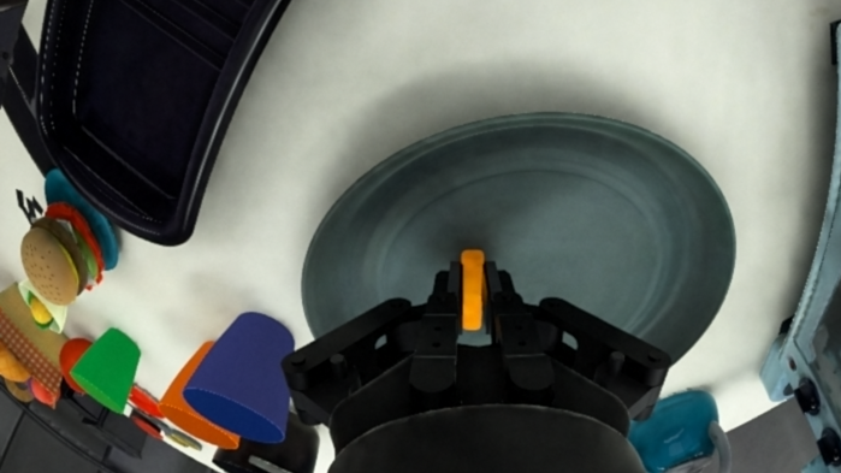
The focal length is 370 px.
Input: Am I, at my fingertips, closer than 0.7 meters to the green cup at column 102, row 372? (yes/no)
Output: Yes.
Input: How much should the end effector move right or left, up or down, and forward or back to get to the teal container at column 675, row 431? (in meters) Reply in plain English.
Output: 0.217 meters right, 0.212 meters down and 0.054 meters forward from the fingertips.
